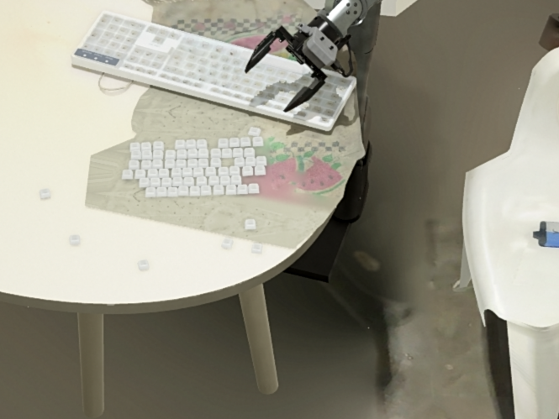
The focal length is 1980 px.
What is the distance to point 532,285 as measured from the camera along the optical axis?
3320mm

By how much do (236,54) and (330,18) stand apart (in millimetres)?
243

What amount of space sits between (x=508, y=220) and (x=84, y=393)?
83.0cm

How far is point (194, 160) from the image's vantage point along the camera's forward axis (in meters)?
3.075

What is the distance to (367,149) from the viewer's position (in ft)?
13.080

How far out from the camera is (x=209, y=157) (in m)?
3.088

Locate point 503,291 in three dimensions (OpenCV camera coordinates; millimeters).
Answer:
(375, 138, 3317)

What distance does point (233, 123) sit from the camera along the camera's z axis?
313.4 cm

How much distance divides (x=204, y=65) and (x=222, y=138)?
0.487 ft

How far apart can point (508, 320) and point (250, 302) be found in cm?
47.8

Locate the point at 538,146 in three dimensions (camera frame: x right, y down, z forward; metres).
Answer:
(0.458, -0.111, 3.502)

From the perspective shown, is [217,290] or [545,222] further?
[545,222]

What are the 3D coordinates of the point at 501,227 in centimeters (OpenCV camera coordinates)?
(38.2, 3.2, 340.7)

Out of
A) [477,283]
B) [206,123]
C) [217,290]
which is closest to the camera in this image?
[217,290]

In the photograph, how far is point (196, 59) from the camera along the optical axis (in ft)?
10.525

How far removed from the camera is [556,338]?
10.553 feet

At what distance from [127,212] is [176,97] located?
24.8cm

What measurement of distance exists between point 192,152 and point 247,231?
178 mm

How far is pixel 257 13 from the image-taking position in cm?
329.1

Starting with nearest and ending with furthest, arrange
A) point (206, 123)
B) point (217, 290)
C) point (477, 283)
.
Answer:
point (217, 290) < point (206, 123) < point (477, 283)

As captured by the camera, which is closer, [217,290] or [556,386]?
[217,290]

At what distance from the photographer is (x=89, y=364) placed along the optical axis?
352.8 cm

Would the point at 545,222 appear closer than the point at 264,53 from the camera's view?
No
